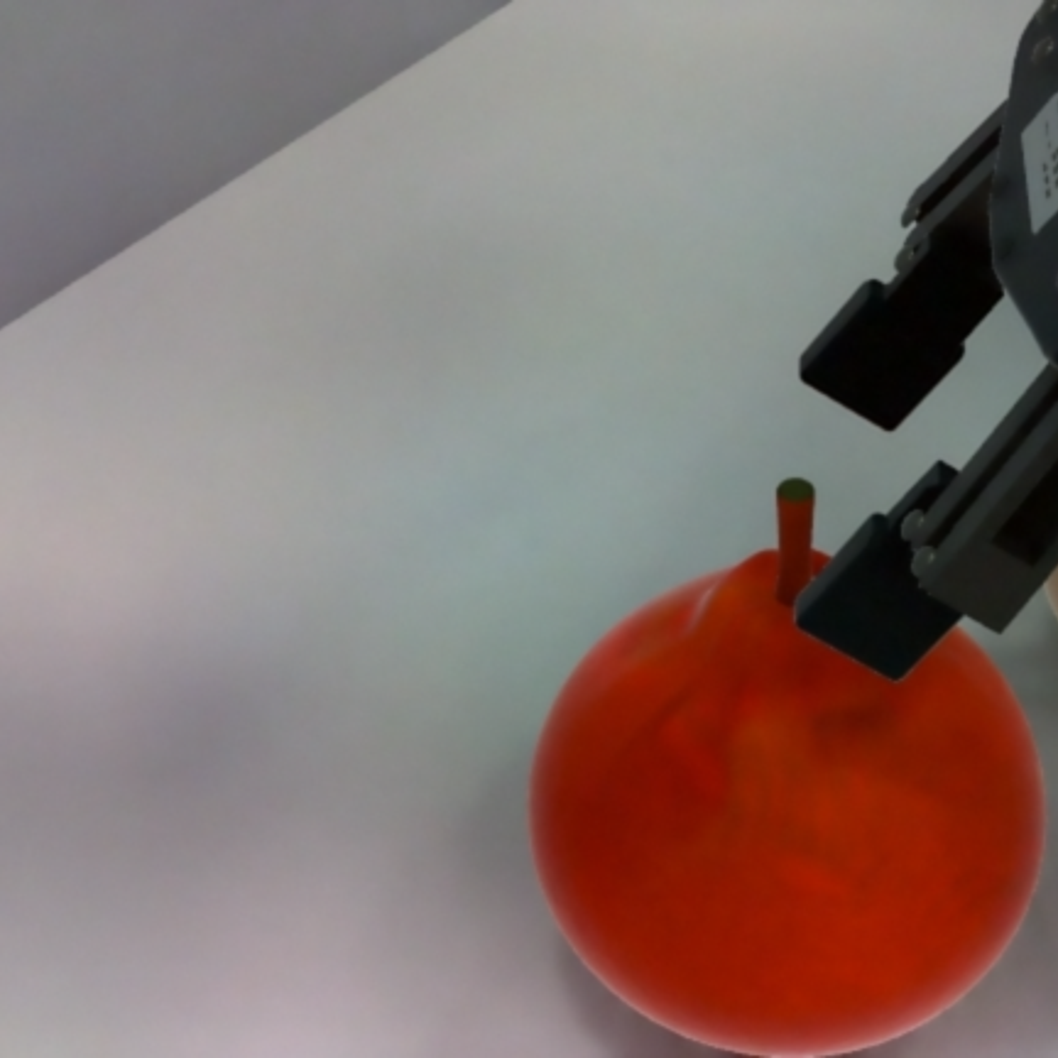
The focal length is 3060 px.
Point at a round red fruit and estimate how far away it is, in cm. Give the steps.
Position in the image: (824, 799)
Opposite edges: (607, 630), (968, 991)
Size in the image = √((968 - 607)² + (991 - 630)²) = 511 px
True size ≈ 8.0 cm
Depth = focal length · true size / size in the image = 3060 · 8.0 / 511 = 47.9 cm
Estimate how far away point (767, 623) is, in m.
0.460
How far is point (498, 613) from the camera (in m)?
0.590
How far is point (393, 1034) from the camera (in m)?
0.502
